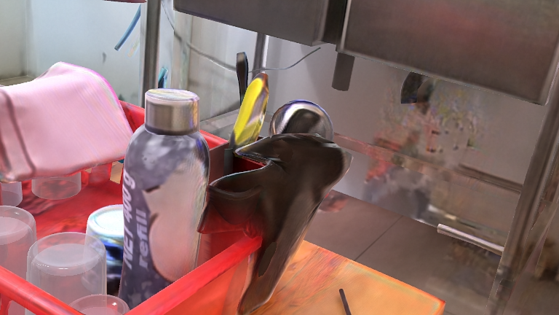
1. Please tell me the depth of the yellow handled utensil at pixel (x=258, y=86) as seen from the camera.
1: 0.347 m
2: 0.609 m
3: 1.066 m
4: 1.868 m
2
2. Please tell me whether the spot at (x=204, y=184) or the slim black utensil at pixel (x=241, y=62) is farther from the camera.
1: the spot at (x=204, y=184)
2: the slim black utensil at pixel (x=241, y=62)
2
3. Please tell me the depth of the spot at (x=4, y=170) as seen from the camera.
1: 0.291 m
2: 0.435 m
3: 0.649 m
3
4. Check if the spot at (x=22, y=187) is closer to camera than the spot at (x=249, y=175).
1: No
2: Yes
1
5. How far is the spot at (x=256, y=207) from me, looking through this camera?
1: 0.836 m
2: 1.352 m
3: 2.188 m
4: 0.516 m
4
